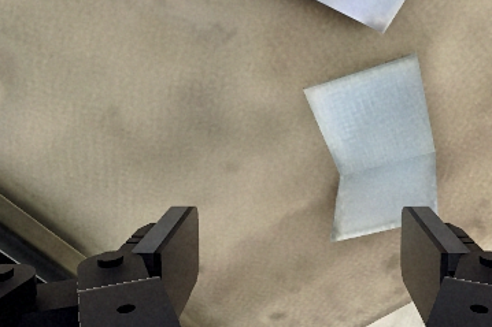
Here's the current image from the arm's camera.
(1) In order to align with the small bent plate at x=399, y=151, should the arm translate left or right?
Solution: right
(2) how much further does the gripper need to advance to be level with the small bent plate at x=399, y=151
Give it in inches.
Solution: 1.7
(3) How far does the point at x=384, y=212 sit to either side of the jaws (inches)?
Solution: right by 1.2
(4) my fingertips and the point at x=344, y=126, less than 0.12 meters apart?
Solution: yes
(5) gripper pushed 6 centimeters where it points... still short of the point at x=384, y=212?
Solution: no
